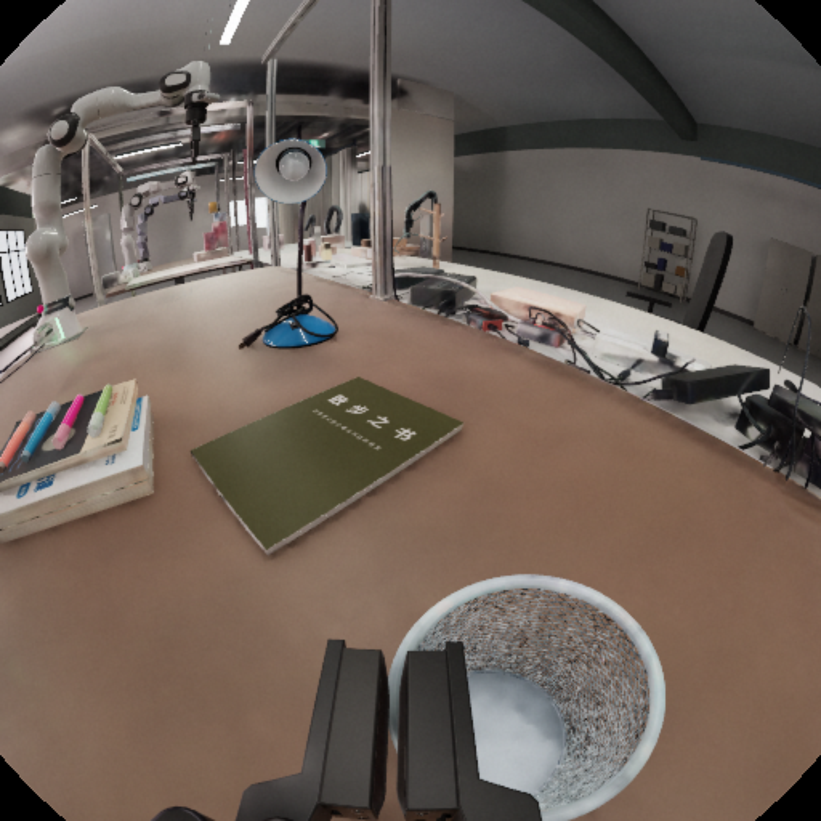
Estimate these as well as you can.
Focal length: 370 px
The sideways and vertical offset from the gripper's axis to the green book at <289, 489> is 0.10 metres to the left and 0.06 metres down.
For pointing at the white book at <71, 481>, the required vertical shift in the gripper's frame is down.
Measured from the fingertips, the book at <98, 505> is 0.34 metres away.
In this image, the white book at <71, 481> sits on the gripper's left.
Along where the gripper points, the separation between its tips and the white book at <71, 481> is 0.15 metres.
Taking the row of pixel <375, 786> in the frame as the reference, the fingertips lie above it.
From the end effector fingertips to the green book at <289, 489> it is 0.23 metres.
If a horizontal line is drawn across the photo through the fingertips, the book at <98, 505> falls above it.
